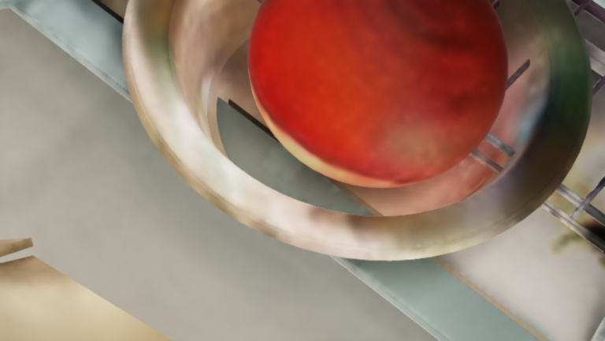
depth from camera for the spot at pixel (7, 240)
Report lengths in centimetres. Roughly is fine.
50 centimeters

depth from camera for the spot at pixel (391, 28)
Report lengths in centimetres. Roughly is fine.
53 centimeters

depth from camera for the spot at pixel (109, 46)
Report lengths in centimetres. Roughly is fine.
59 centimeters

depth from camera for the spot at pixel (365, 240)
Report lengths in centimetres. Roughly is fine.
52 centimeters

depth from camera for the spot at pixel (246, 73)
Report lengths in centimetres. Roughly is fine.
60 centimeters

